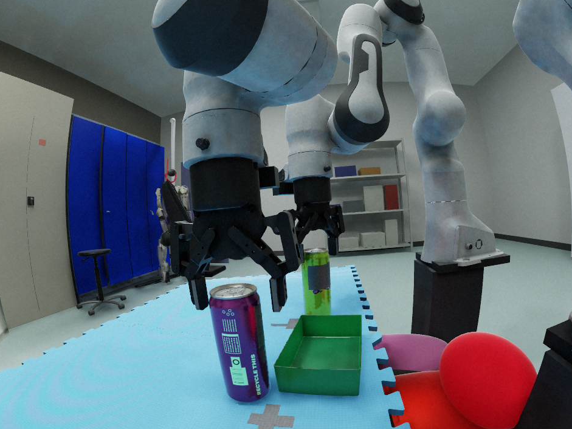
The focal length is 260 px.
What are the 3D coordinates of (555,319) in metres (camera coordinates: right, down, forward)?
(1.378, 0.526, 0.710)

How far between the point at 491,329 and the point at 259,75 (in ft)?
4.608

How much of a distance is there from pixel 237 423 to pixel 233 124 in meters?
0.316

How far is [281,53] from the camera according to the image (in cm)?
16.5

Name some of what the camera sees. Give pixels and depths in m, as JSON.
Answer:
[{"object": "green tray", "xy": [316, 346], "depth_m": 0.386}, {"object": "purple can", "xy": [241, 370], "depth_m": 0.246}, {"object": "stool", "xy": [95, 253], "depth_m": 1.544}]

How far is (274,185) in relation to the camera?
0.315 meters

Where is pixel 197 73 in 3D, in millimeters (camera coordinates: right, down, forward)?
(-92, -146, 228)

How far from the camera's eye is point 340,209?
53.6 centimetres

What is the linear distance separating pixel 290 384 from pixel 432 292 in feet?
1.278

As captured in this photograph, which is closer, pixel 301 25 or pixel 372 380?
pixel 301 25

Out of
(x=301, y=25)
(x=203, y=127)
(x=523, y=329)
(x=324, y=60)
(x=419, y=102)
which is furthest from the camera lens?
(x=523, y=329)

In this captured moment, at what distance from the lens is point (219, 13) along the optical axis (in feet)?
0.376

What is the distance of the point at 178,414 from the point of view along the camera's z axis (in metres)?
0.221

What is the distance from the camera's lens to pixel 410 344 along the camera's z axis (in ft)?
1.445

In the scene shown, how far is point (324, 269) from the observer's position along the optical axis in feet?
1.607

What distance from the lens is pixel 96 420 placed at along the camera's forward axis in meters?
0.175

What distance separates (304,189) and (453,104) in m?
0.362

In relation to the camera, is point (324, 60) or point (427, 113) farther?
point (427, 113)
